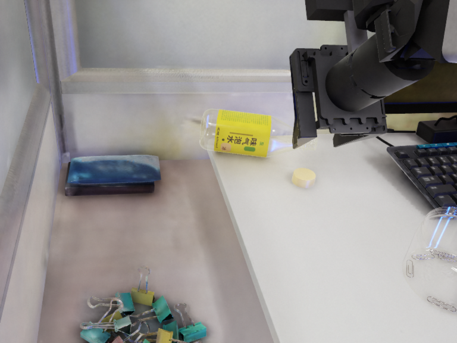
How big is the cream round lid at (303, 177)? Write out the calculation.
Physical size: about 3.1 cm
Edge pixels: (292, 175), (314, 180)
Size in the image = sqrt((314 - 292)^2 + (180 - 175)^2) = 23 px
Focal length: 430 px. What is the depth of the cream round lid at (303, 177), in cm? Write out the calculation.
Distance from the camera = focal length * physical size / size in the image = 430 * 3.1 / 23 = 58.0 cm
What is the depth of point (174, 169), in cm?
70.6
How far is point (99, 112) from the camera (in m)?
0.65
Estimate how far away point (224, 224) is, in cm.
60.8
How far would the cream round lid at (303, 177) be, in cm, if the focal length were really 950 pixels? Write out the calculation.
Distance from the camera = focal length * physical size / size in the image = 950 * 3.1 / 23 = 128.0 cm
